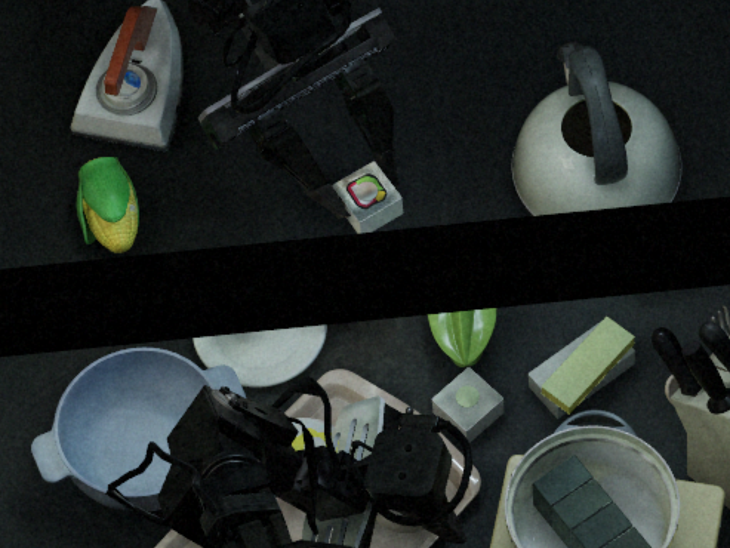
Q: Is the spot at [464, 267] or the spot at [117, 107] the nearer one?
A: The spot at [464, 267]
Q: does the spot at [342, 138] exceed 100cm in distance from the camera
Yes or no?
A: Yes
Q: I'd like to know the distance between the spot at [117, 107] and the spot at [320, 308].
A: 153cm
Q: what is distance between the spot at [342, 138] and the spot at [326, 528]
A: 42cm
